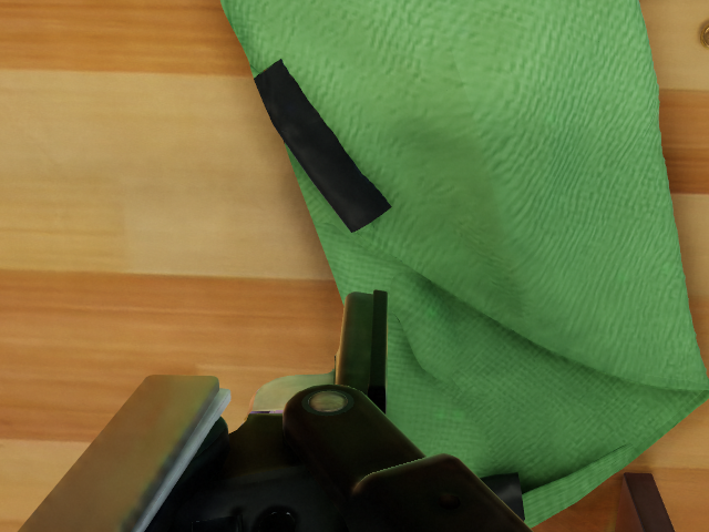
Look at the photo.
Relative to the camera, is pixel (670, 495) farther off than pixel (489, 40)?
yes
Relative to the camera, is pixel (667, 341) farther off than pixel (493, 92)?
yes
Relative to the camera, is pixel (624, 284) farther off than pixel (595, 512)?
no
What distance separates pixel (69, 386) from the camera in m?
0.289 m
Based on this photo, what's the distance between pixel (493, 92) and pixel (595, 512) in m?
0.155 m
